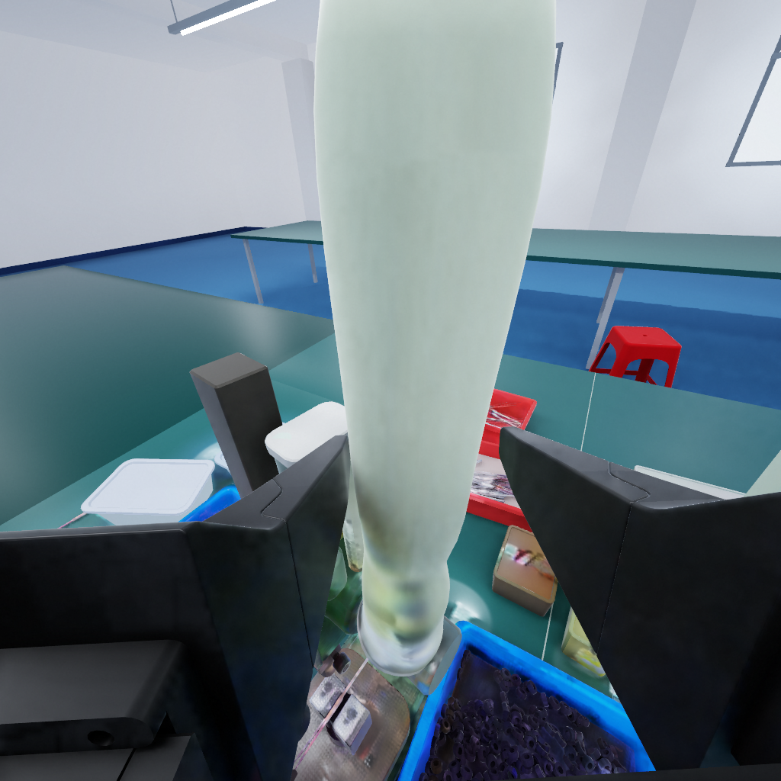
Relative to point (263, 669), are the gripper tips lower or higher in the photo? higher
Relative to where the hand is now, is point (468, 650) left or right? right
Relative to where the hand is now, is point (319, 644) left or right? left
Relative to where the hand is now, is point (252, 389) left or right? left
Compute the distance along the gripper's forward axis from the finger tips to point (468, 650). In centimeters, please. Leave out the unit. 17.7
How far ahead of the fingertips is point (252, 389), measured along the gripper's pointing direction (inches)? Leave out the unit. 1.0
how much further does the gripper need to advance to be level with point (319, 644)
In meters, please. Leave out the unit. 0.045
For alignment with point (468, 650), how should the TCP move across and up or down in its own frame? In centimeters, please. right: 8.7, then down: 37.4
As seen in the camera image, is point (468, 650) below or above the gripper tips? below
